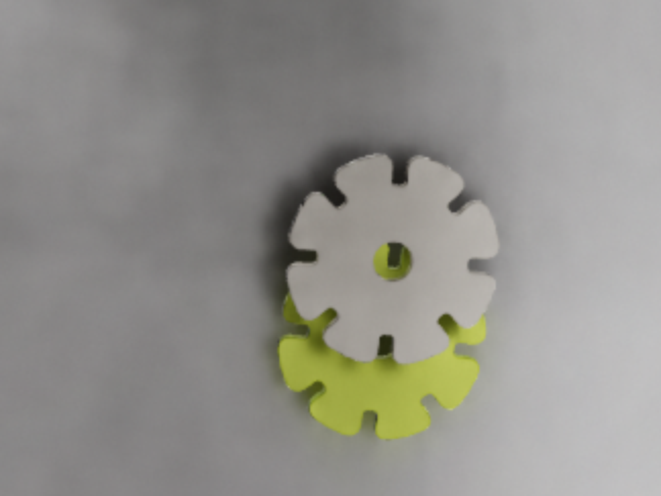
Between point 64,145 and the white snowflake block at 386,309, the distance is 5.4 cm.
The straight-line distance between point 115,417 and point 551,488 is 7.1 cm.
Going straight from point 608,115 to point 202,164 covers 6.1 cm.
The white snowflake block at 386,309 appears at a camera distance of 20.2 cm.
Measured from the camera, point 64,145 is 19.7 cm away.
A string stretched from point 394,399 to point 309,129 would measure 4.4 cm.
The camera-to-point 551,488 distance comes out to 21.5 cm.
